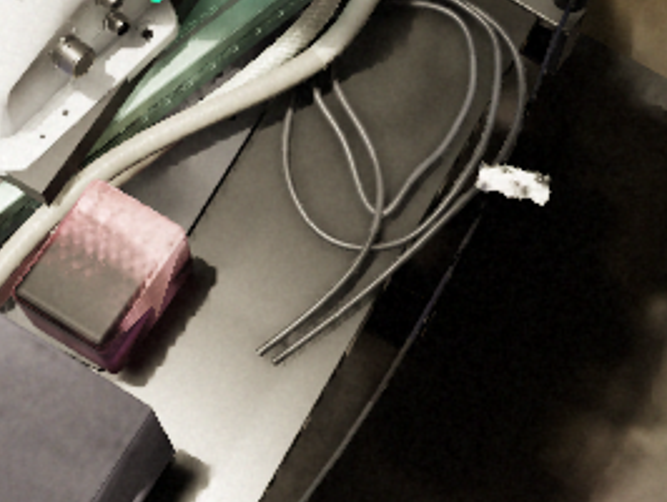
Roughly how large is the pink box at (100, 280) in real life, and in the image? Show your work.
Real size ≈ 10.5 cm
Opposite edges: (59, 341), (150, 208)
Size in the image = √((150 − 59)² + (341 − 208)²) = 161 px
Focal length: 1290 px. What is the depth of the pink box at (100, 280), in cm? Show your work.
Depth = focal length × real size ÷ size in the image = 1290 × 10.5 ÷ 161 = 84.1 cm
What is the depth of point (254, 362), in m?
0.87
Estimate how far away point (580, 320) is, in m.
1.76
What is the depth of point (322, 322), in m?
0.87
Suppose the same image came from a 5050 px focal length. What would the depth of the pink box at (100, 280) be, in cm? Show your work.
Depth = focal length × real size ÷ size in the image = 5050 × 10.5 ÷ 161 = 329.3 cm
